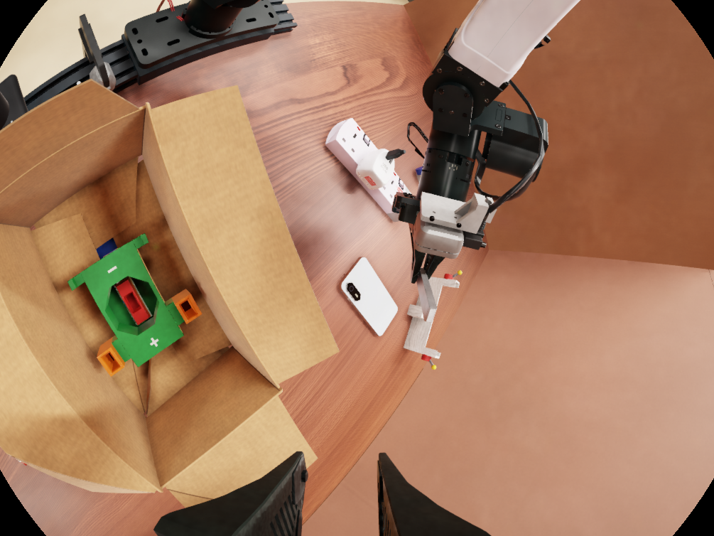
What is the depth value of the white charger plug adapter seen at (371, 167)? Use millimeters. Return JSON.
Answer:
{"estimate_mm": 393}
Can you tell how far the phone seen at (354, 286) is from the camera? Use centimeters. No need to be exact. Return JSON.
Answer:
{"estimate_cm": 46}
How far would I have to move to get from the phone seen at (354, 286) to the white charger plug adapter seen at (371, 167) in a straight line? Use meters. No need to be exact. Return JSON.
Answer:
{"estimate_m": 0.19}
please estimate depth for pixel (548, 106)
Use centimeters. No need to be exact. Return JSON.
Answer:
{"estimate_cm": 48}
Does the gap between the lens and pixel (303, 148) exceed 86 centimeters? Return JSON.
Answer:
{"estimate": false}
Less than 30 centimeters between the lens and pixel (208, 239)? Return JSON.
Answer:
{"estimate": true}
